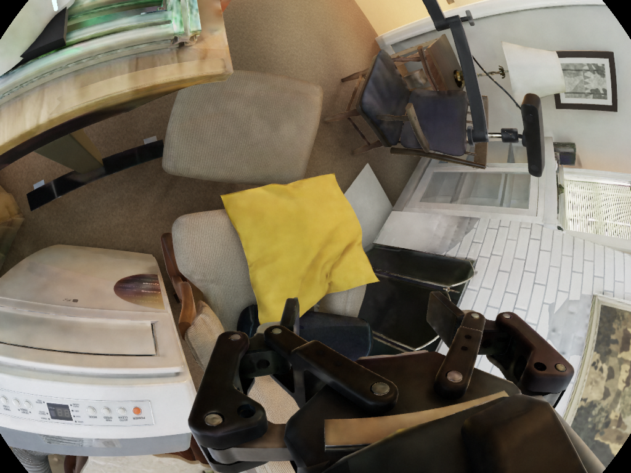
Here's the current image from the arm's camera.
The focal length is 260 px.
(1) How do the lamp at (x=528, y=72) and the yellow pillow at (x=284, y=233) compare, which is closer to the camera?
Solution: The yellow pillow
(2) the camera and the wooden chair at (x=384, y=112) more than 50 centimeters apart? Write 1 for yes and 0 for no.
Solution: 1
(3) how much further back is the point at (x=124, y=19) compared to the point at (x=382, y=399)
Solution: 9.2 centimeters
